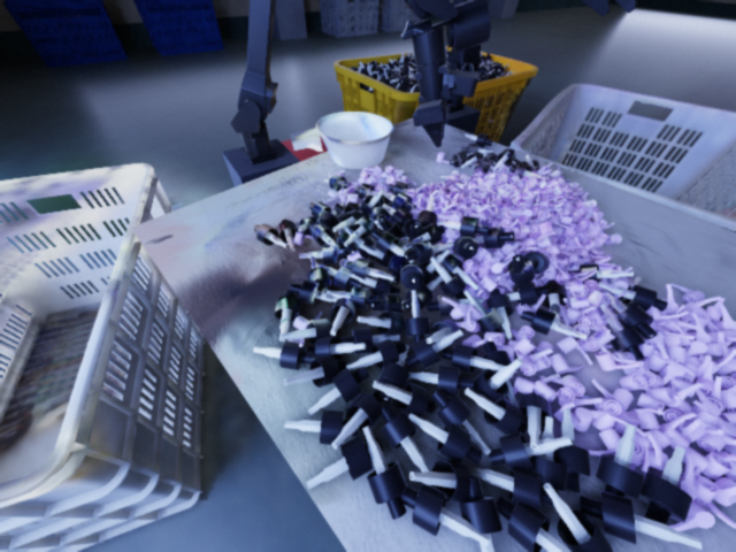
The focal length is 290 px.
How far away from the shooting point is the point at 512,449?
265mm

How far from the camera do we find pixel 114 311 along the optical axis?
1.412 ft

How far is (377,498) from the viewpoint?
0.24m

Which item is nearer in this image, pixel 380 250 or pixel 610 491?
pixel 610 491

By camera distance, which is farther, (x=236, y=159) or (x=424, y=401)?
(x=236, y=159)

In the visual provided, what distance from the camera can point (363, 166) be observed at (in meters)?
0.64

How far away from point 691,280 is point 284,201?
2.261 feet

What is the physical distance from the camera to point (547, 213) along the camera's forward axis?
46.1 centimetres

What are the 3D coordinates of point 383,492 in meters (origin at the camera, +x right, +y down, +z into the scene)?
(0.013, 0.180, 0.241)

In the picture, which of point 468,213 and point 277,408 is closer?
point 277,408

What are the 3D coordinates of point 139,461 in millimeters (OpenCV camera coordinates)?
(-327, 266, 416)

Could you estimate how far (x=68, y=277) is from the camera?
0.79m

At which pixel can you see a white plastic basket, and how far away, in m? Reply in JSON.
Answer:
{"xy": [554, 122], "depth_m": 1.127}

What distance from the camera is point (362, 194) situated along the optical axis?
0.55 m

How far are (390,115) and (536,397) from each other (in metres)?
1.16

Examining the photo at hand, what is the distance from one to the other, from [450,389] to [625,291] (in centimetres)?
27.9

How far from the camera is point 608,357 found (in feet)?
1.10

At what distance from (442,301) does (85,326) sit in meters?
1.01
